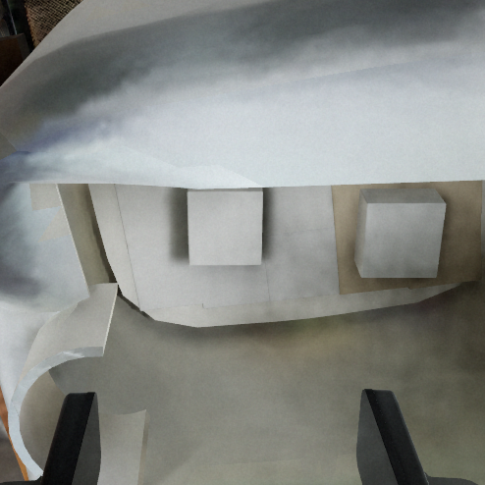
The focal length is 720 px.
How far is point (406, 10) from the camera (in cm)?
18.9
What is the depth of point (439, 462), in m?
0.362
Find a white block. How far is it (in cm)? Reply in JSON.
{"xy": [404, 242], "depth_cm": 43.1}
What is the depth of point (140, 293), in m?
0.477
